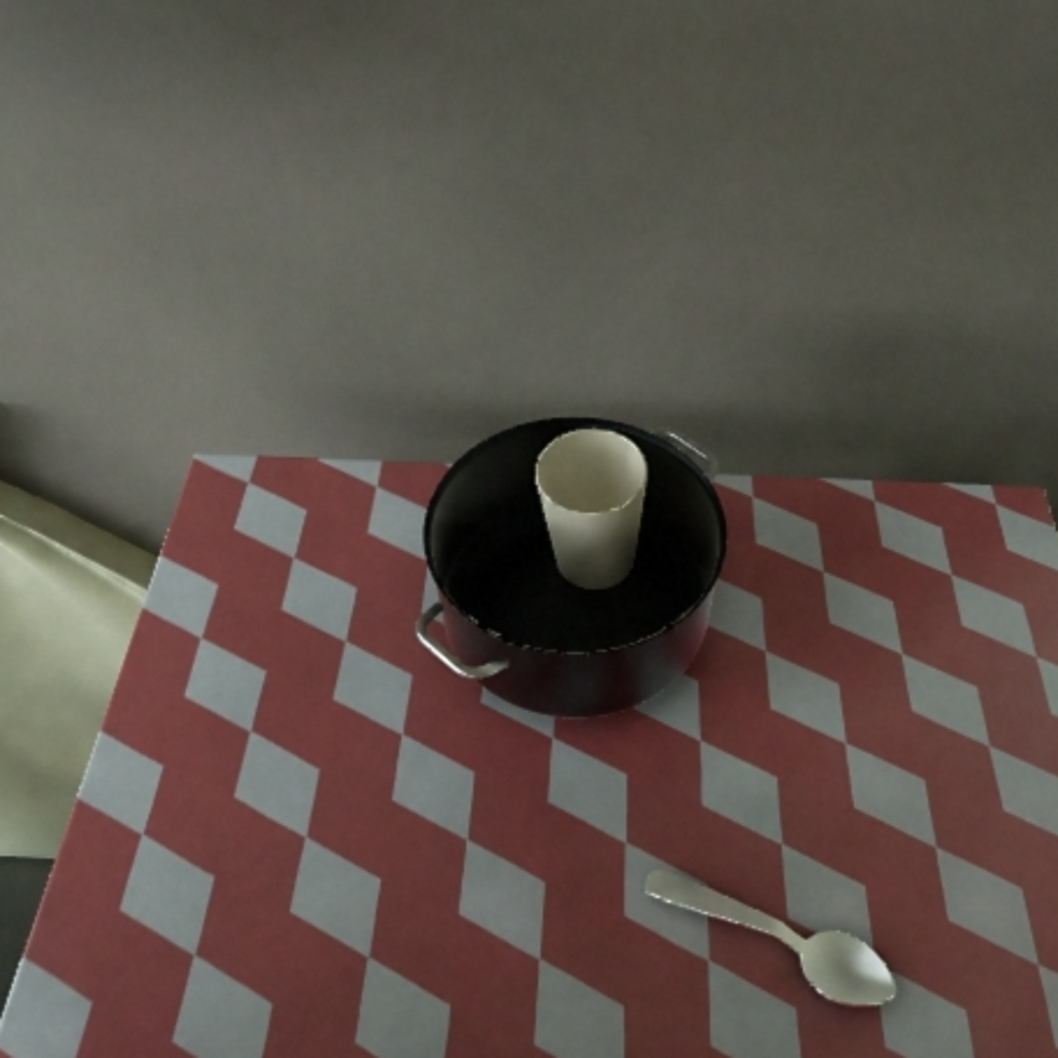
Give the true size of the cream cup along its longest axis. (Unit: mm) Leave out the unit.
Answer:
104
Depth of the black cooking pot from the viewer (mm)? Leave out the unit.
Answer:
671
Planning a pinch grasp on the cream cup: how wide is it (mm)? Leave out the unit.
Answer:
59
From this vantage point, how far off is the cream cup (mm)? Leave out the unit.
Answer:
642
